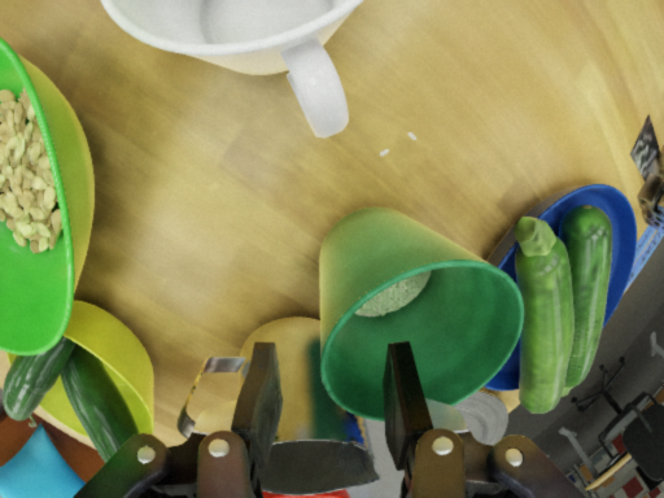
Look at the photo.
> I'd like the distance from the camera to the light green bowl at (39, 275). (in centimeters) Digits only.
13.0
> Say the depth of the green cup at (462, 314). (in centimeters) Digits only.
13.6
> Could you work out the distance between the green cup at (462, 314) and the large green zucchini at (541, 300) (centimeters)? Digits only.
6.1
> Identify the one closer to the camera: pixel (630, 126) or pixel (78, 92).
pixel (78, 92)
